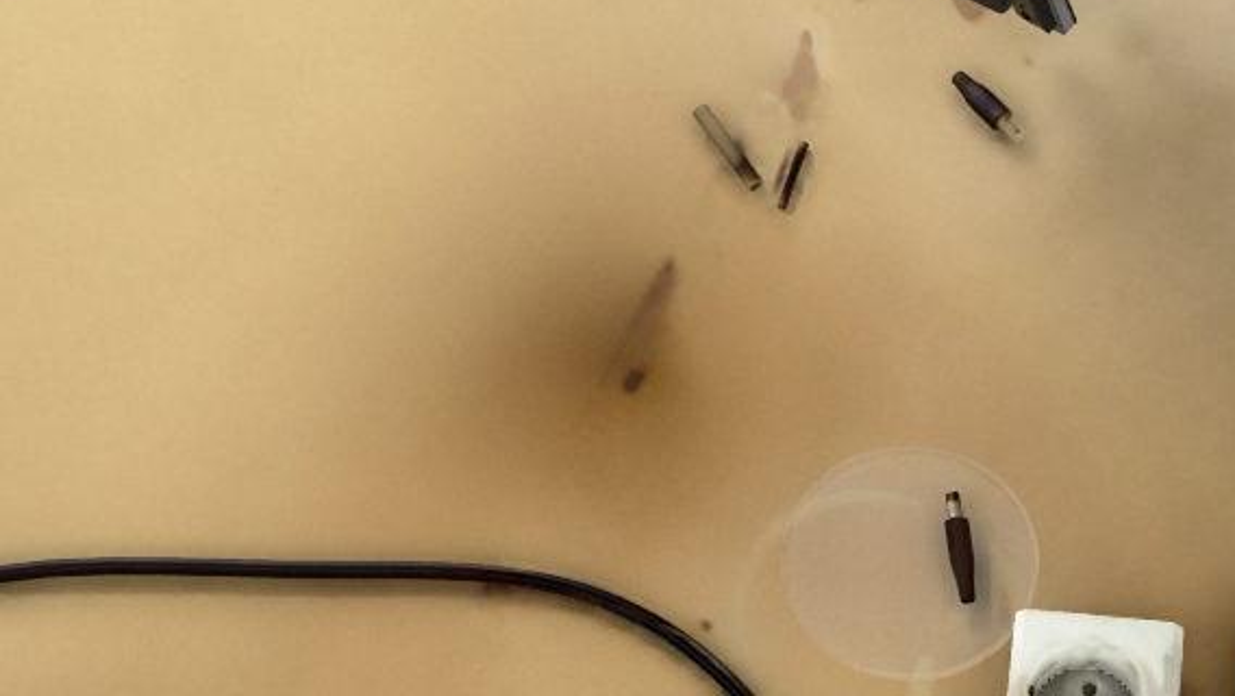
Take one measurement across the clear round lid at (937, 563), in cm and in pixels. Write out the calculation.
Actual span ≈ 9.4 cm
Edges: (781, 563), (1038, 563)
Span in the image = 1038 - 781 = 257 px
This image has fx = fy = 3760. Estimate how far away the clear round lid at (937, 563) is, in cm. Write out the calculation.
Distance from the camera = focal length * actual span / span in the image = 3760 * 9.4 / 257 = 137.5 cm
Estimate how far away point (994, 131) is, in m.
1.47
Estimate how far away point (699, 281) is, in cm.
144.3
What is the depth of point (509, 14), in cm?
151.5
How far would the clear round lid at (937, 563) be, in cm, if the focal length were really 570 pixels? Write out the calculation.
Distance from the camera = focal length * actual span / span in the image = 570 * 9.4 / 257 = 20.8 cm
